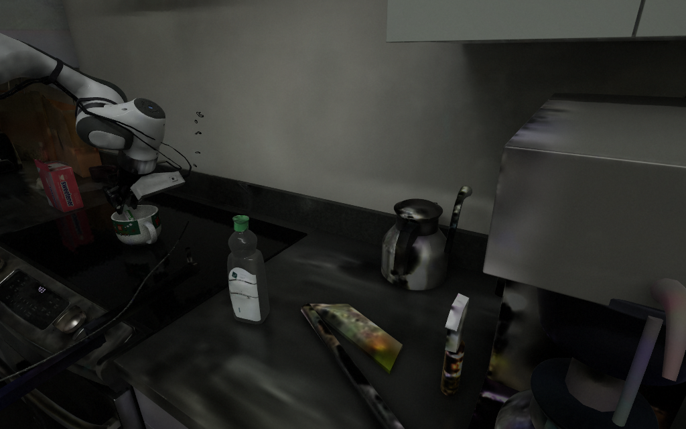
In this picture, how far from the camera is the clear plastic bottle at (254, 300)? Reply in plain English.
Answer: Seen from the camera, the clear plastic bottle at (254, 300) lies at a depth of 0.747 m.
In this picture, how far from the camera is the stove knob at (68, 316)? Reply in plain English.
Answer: Seen from the camera, the stove knob at (68, 316) lies at a depth of 0.780 m.
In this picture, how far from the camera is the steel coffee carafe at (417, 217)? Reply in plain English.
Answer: Seen from the camera, the steel coffee carafe at (417, 217) lies at a depth of 0.831 m.
